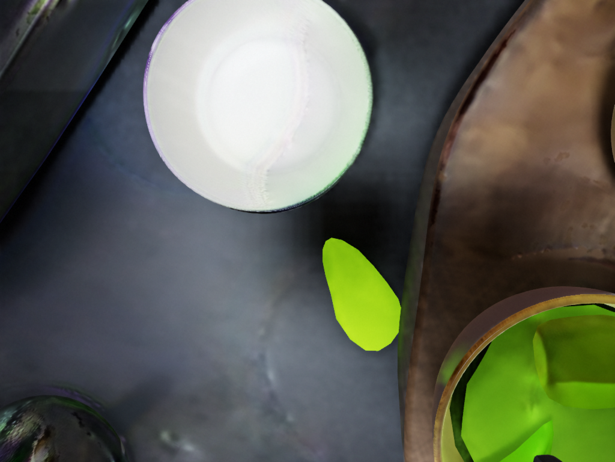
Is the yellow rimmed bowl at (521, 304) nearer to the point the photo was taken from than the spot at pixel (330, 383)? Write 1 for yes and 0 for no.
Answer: 1
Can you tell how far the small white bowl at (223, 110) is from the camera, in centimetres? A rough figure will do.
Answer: ~36 cm.
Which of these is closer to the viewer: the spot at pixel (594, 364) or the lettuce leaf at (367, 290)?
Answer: The spot at pixel (594, 364).
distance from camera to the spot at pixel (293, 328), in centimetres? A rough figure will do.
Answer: ~38 cm.
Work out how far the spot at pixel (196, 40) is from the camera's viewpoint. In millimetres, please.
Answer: ~331 mm.
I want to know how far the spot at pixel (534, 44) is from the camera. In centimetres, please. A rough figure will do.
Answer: ~27 cm.
